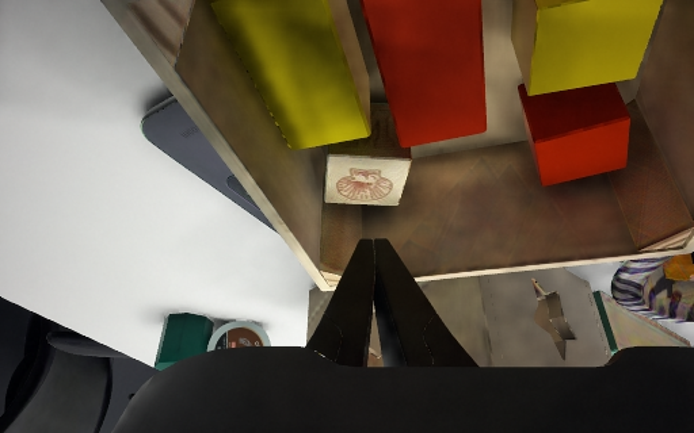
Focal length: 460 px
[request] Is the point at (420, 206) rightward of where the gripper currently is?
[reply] Yes.
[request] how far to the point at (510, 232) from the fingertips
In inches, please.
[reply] Approximately 2.4 inches.
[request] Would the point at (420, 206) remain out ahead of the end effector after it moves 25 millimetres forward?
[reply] Yes.
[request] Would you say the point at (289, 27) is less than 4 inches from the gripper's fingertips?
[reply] Yes.
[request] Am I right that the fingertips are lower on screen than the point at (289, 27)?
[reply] Yes.
